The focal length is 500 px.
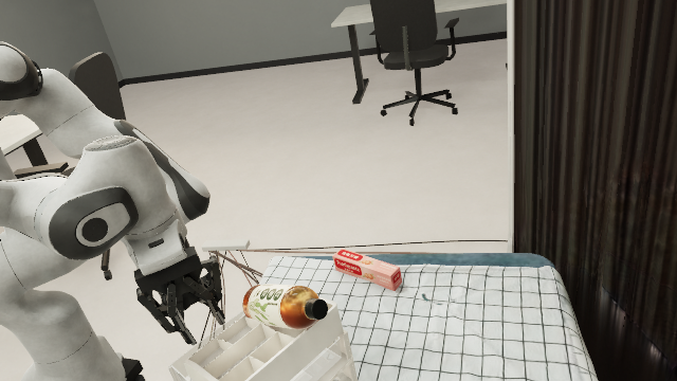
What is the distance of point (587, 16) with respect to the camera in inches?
40.97

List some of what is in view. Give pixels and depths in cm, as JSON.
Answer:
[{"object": "brown tea bottle", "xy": [260, 305], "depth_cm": 80.4}, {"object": "pink toothpaste box", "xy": [371, 270], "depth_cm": 118.8}]

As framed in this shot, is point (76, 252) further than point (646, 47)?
No

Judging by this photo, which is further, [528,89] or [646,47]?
[528,89]

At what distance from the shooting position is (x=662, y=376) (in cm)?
134.7

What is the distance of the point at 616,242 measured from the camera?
4.038ft

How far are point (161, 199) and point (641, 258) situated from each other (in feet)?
3.637

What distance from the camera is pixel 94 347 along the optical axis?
0.976m

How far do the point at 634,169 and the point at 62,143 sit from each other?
1.204m

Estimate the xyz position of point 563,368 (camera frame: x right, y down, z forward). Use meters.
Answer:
(0.409, 0.324, 0.912)

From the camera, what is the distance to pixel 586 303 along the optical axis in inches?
54.48

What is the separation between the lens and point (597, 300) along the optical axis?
1353 mm

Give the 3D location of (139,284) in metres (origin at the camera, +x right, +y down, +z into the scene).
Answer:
(-0.281, 0.132, 0.707)

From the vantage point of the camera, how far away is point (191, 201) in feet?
3.425

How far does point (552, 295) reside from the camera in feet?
3.538

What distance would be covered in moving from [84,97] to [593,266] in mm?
1273

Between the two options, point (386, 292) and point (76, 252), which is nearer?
point (76, 252)

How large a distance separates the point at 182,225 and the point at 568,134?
91.1 centimetres
